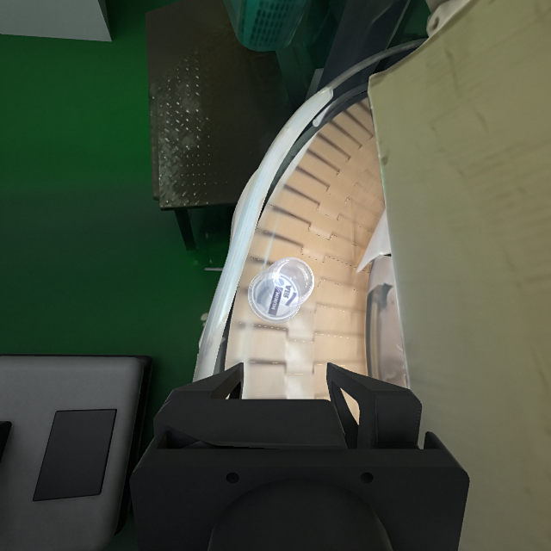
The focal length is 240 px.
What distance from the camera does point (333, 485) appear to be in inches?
2.79

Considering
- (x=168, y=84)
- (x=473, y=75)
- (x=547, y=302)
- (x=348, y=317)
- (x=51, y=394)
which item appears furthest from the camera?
(x=168, y=84)

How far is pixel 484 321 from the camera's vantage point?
0.122 metres

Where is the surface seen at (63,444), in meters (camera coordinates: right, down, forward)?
(-0.560, 0.447, 0.629)

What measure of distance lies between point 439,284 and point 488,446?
0.080m

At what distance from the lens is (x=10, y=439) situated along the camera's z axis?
2.018 ft

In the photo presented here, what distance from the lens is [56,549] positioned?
576 millimetres

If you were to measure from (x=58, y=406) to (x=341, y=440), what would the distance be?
0.899 metres

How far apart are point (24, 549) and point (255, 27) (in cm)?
145.9

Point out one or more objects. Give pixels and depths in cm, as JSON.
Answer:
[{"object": "curved guide rail", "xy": [243, 232], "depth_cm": 24.8}, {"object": "clear plastic water cup", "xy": [285, 293], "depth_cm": 21.8}]

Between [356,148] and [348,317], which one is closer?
[348,317]

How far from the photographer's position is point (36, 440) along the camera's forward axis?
625 millimetres

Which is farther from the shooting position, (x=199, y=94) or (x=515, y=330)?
(x=199, y=94)

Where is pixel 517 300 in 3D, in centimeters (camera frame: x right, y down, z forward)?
(11.7, 1.2, 11.5)

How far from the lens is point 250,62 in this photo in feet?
2.914

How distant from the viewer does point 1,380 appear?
0.645 meters

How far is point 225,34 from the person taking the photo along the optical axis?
2.960ft

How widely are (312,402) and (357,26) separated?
0.879m
